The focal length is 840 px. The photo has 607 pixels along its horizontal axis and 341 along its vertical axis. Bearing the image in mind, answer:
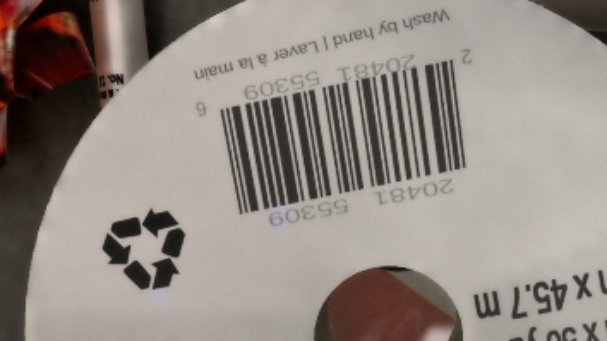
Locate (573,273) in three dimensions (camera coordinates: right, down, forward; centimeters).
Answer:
(3.7, 1.4, 11.1)

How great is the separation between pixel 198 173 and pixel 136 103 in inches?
0.48

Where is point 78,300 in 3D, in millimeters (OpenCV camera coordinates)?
(-30, 18, 116)

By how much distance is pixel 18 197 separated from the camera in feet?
0.636

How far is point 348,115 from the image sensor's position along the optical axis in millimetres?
113

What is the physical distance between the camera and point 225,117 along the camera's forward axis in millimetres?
114

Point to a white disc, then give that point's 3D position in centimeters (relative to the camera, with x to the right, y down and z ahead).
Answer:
[179,323], at (-1.7, 2.1, 11.5)

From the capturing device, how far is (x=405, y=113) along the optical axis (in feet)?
0.368

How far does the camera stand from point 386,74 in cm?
11.2

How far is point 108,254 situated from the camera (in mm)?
116

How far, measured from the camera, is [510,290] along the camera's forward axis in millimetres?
111

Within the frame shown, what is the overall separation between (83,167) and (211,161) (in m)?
0.017

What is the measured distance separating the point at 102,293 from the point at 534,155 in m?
0.062

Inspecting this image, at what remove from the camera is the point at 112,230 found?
116mm
